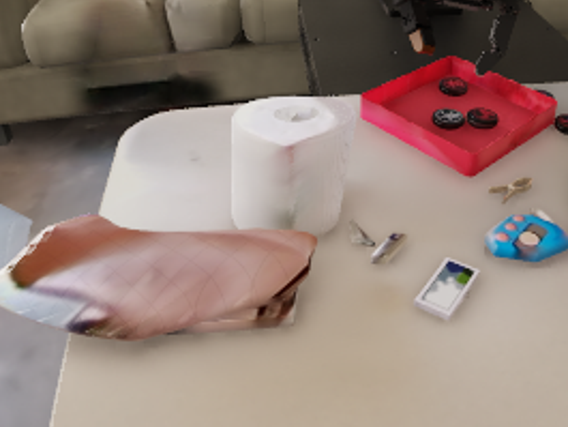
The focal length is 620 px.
depth reading for point <481, 131>: 77.5 cm
camera proximity the white paper roll at <296, 168> vs point <517, 65>: the white paper roll at <296, 168>
shallower of the pinkish-brown pouch at <238, 269> and point <440, 104>: the pinkish-brown pouch at <238, 269>
camera depth of the small printed box at <446, 280>: 56.7 cm
point <13, 290> vs the red plastic tray at <414, 97> nearer camera: point <13, 290>
direct distance the blue gadget at <532, 232>–the small printed box at <446, 280>: 11.2 cm
